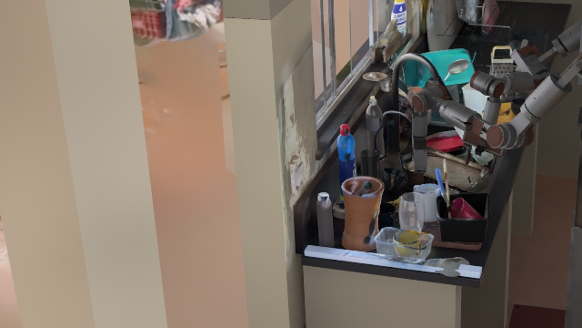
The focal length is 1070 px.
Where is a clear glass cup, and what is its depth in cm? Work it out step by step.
Location: (409, 220)
Edge pixels: (399, 212), (424, 212)
Span in pixels = 424 − 399 = 25 px
Real span ≈ 7.9 cm
Depth = focal length × real span ÷ span in pixels = 1070 × 7.9 ÷ 25 = 338.1 cm
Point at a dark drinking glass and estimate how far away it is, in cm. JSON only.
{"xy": [371, 169], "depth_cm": 376.2}
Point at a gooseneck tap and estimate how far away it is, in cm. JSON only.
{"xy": [428, 65], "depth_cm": 383.2}
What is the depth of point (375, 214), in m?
3.370
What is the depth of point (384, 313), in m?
3.400
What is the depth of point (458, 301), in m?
3.359
